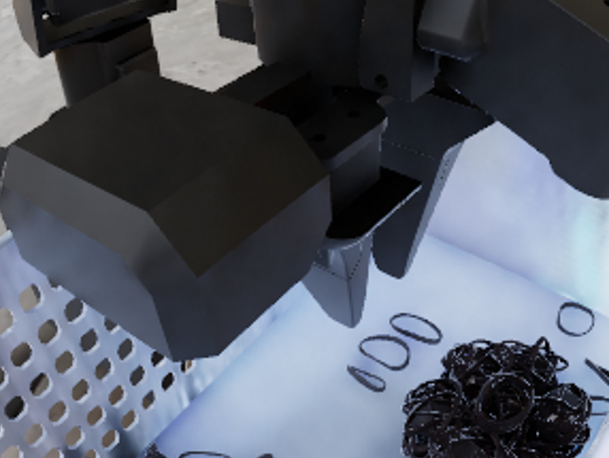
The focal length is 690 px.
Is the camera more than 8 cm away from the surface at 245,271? Yes.
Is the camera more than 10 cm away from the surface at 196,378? Yes.
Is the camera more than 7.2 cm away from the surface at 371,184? Yes.
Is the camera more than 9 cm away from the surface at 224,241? Yes.
